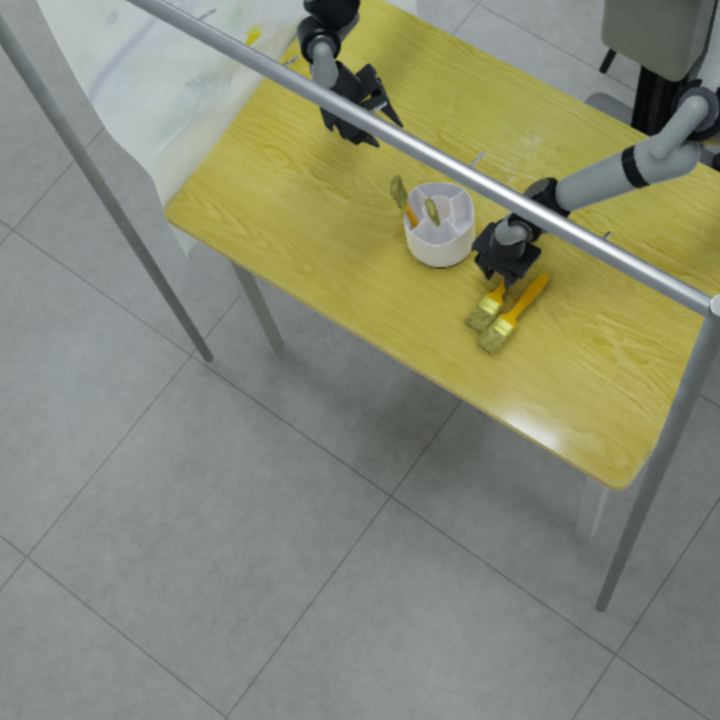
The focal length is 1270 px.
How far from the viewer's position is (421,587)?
9.231ft

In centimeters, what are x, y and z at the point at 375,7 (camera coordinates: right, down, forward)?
(3.1, -69.0, 247.3)

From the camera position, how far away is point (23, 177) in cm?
329.2

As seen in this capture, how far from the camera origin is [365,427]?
9.699 ft

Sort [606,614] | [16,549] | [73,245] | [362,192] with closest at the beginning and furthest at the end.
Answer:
[362,192] < [606,614] < [16,549] < [73,245]

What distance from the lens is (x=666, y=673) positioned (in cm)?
269.4

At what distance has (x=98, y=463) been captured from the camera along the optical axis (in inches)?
118.00

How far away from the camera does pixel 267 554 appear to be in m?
2.877

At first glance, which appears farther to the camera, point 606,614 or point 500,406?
point 606,614

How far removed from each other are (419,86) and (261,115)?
0.305 meters

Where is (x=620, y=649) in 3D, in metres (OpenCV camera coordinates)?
(0.557, 0.619, 2.721)

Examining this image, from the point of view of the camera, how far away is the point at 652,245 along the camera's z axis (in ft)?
7.335

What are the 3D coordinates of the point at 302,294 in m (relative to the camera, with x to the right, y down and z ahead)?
(-0.104, -0.118, 2.277)

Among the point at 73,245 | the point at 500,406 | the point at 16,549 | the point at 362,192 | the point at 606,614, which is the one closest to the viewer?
the point at 500,406

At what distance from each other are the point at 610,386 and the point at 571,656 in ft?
2.698

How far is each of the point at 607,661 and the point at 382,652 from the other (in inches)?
19.01

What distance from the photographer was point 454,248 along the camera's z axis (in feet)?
7.202

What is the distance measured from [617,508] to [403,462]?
19.38 inches

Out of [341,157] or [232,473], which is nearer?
[341,157]

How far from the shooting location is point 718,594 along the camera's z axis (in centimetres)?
273.8

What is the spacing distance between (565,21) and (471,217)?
124.8cm

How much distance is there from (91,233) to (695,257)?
5.302 ft
